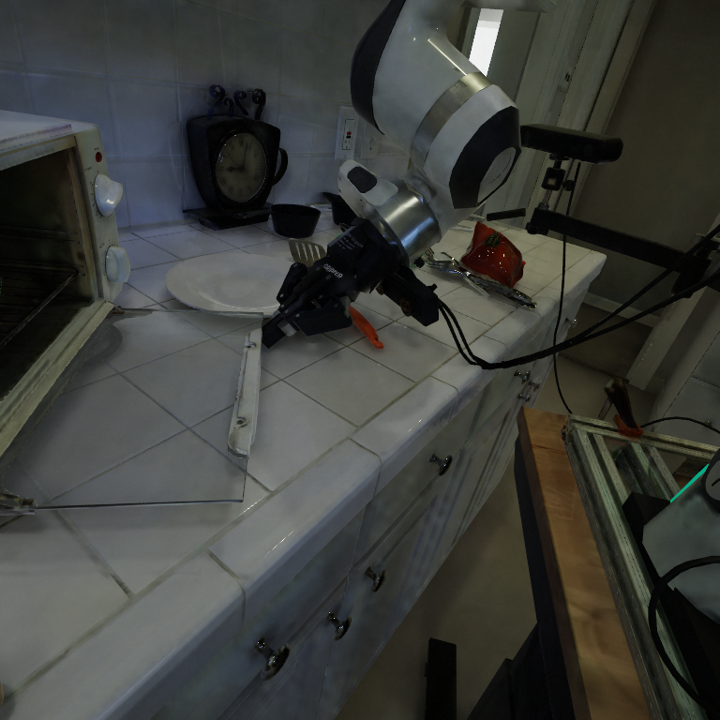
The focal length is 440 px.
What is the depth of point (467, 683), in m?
1.085
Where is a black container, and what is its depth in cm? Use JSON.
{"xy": [307, 217], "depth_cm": 84.3}
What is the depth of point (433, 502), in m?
0.749
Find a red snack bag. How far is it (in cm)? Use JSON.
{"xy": [502, 262], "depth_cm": 78.9}
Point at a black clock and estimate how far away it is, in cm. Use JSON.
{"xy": [240, 175], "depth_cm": 82.9}
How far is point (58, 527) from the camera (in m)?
0.294
